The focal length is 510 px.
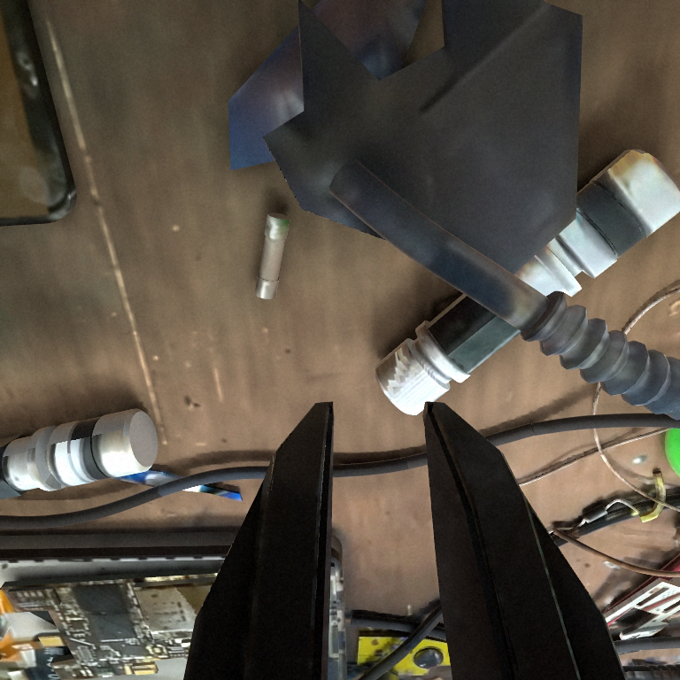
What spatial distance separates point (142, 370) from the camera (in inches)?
5.33

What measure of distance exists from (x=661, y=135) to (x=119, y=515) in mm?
175

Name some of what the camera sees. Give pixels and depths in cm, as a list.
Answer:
- glass fuse (279,231): 11.4 cm
- dark phone motherboard (121,626): 16.2 cm
- dark grey angular block (404,153): 6.9 cm

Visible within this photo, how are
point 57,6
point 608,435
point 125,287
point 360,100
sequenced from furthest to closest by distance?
point 608,435, point 125,287, point 57,6, point 360,100

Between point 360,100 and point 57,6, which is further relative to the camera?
point 57,6

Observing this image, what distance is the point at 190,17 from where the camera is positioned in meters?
0.101

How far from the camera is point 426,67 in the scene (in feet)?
0.217

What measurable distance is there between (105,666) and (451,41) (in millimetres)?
203

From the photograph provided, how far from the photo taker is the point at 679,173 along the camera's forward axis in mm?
115

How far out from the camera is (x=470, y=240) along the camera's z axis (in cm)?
7.3

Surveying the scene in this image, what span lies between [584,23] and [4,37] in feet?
0.374

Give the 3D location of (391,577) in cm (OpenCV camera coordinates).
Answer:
(1.7, 7.9, 17.0)

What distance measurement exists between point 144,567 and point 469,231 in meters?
0.145

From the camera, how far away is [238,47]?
103mm

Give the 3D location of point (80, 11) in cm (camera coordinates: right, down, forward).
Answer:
(-5.1, -6.5, 10.0)

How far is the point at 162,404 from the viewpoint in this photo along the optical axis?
14.0cm

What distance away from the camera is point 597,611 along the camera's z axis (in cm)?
6.4

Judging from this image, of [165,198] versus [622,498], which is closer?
[165,198]
